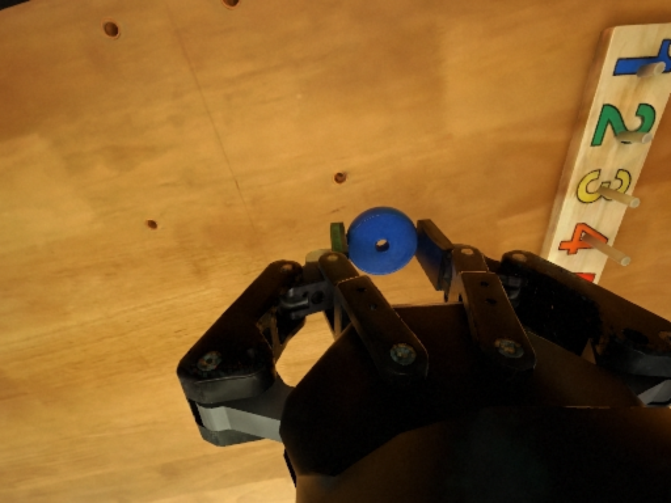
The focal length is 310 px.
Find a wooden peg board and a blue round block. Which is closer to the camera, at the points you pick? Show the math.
Wooden peg board: at (627, 54), depth ≈ 20.2 cm
Blue round block: at (382, 227), depth ≈ 15.6 cm
Depths: 15.6 < 20.2
Answer: blue round block
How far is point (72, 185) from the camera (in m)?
0.238
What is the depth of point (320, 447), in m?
0.061
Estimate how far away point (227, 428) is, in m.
0.081
